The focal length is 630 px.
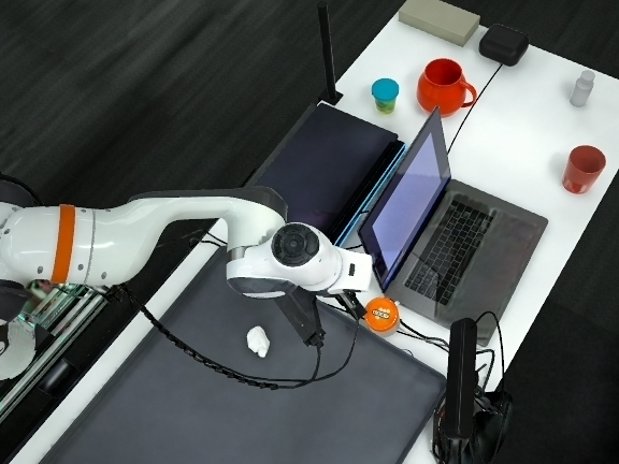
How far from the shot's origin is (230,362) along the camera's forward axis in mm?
1383

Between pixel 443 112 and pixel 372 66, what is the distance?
28.1 centimetres

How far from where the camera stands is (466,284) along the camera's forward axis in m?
1.403

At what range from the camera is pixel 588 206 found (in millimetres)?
1479

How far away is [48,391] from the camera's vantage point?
1.575m

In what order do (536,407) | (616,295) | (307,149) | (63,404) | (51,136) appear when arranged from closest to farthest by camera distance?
(63,404) < (307,149) < (536,407) < (616,295) < (51,136)

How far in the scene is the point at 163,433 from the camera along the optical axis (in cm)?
132.3

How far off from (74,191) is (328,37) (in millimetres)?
1511

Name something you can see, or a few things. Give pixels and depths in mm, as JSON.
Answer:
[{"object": "plain box", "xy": [428, 12], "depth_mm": 1794}, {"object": "red tumbler", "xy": [591, 163], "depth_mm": 1485}, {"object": "red jug", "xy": [446, 92], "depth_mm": 1567}, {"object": "black case", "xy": [504, 38], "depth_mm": 1689}, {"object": "grey laptop", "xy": [433, 271], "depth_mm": 1427}]

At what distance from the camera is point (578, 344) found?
2073 millimetres

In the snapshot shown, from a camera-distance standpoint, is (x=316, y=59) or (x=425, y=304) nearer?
(x=425, y=304)

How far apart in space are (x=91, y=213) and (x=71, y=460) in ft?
2.200

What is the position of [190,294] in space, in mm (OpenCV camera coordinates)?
(-275, 146, 1474)

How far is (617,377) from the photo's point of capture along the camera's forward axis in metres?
2.006

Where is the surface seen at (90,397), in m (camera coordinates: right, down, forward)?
(-0.471, 0.358, 1.382)

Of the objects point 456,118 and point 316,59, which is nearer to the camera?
point 456,118

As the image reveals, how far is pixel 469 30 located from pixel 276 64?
126.8cm

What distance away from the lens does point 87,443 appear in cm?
133.1
